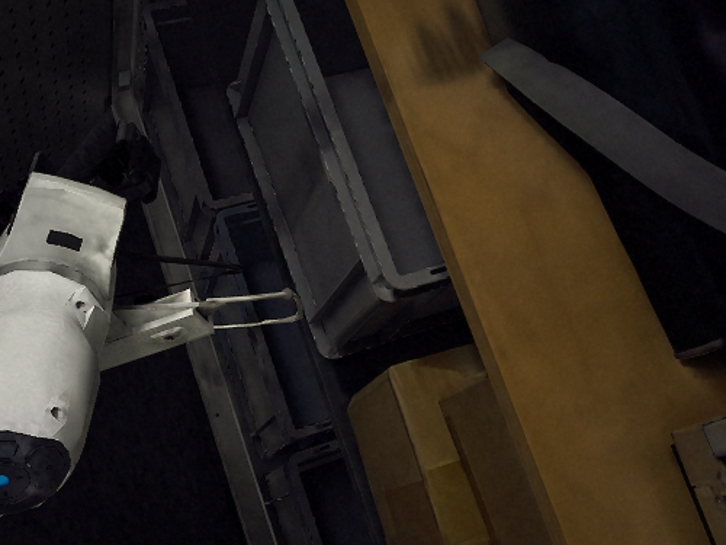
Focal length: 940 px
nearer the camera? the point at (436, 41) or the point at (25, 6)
point at (436, 41)

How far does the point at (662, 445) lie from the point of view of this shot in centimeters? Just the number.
70.7

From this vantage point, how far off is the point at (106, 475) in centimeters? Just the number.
176.4

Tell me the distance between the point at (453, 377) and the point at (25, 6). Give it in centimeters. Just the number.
78.3

